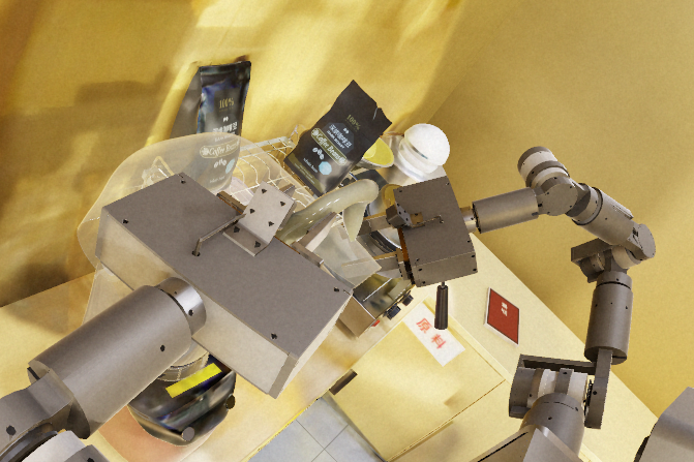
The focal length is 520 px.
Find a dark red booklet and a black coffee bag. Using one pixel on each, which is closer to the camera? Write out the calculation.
Dark red booklet: at (505, 315), depth ≈ 165.6 cm
Black coffee bag: at (359, 129), depth ≈ 100.2 cm
Compare the depths: 100.2 < 165.6
Closer to the camera: black coffee bag
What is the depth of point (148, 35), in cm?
59.7
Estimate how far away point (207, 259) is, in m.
0.303
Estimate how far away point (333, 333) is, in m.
1.179
